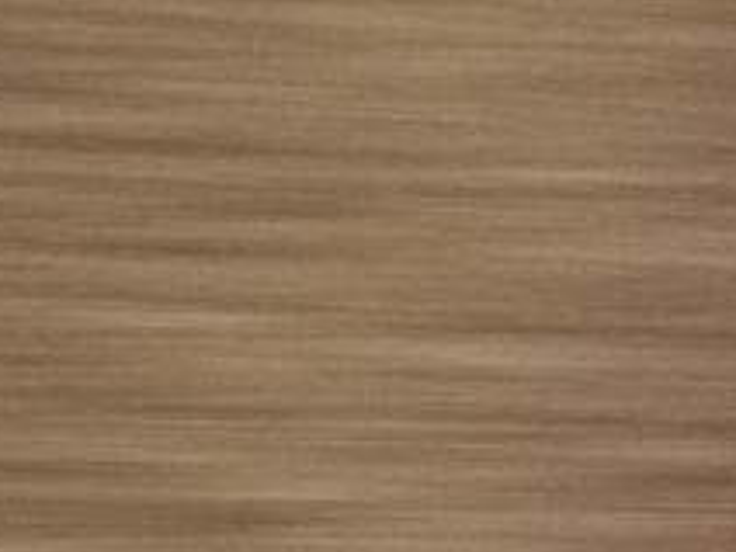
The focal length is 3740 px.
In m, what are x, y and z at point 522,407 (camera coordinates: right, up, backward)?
(0.049, -0.042, -1.181)

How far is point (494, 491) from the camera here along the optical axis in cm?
121.0

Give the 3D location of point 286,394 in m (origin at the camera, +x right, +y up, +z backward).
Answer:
(-0.025, -0.036, -1.155)

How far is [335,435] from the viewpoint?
3.852ft

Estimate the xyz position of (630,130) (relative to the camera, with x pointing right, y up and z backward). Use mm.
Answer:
(77, 43, -1096)

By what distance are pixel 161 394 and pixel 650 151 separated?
6.64 inches

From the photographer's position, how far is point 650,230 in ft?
3.71

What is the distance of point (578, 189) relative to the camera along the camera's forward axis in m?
1.11

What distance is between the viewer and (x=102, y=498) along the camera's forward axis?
1.18 meters

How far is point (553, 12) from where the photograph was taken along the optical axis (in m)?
1.05

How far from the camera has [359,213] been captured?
1101mm

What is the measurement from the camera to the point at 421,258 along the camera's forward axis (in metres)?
1.12

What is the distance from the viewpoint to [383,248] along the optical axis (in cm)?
111.4
